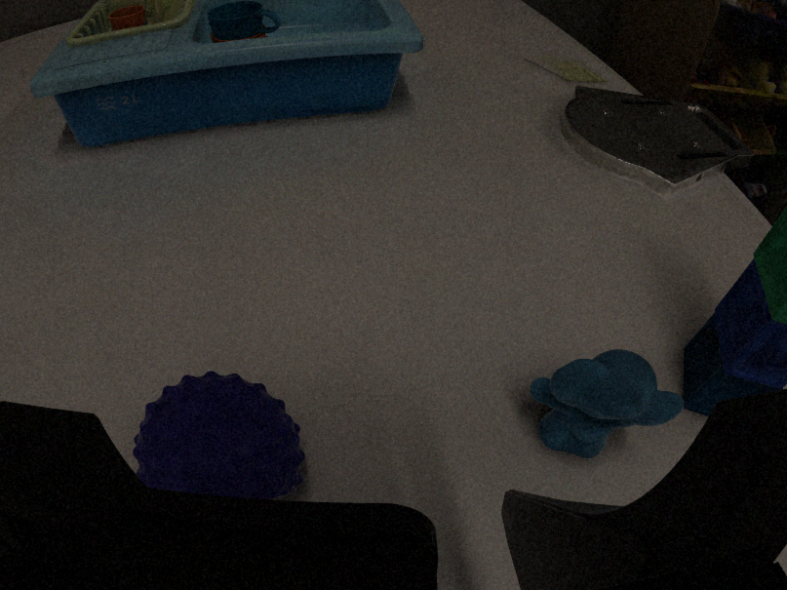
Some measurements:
[INFO] fingertips to the blue cup: left 15.7 cm, up 18.3 cm, forward 37.1 cm
[INFO] fingertips to the surface at (581, 207): right 17.3 cm, up 1.8 cm, forward 31.1 cm
[INFO] the blue block at (760, 359) side relative to gripper (left/right): right
[INFO] finger-to-blue toy at (600, 388) gap: 12.1 cm
[INFO] closer to TCP (the surface at (620, 239)/the surface at (437, 369)): the surface at (437, 369)
[INFO] jaw tips to the blue block at (760, 359) forward along the approach axis: 8.9 cm
